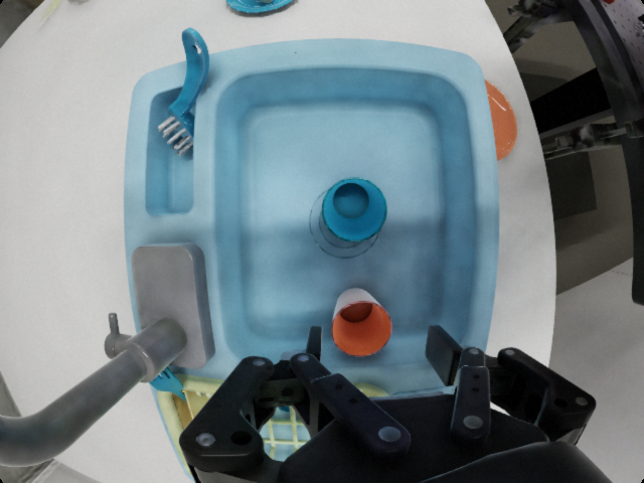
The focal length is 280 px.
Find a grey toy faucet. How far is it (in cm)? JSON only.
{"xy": [161, 340], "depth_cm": 12.8}
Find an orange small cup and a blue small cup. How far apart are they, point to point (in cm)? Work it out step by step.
Orange small cup: pixel (353, 308), depth ~ 22.0 cm
Blue small cup: pixel (354, 208), depth ~ 21.6 cm
Gap across the image ~ 8.1 cm
Depth gap = 22.0 - 21.6 = 0.4 cm
Straight-line distance = sqrt(gap across the image**2 + depth gap**2) = sqrt(8.1**2 + 0.4**2) = 8.1 cm
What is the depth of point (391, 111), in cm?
20.7
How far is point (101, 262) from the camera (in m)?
0.27
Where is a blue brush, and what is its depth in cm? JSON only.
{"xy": [196, 68], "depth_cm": 14.4}
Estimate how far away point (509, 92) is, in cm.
24.0
